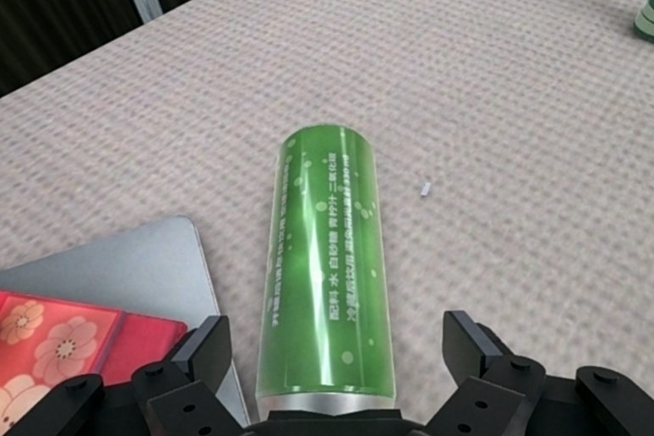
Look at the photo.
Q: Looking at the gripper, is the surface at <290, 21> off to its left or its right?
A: Confirmed: left.
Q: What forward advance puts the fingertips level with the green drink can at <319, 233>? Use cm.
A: I'd say 0.9 cm.
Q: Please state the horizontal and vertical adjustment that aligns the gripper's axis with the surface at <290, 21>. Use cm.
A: The gripper should go 4.3 cm to the left and 19.7 cm up.
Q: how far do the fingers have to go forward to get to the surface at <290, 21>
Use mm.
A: 233 mm from the fingertips.
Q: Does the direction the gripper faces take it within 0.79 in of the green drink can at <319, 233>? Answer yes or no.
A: No
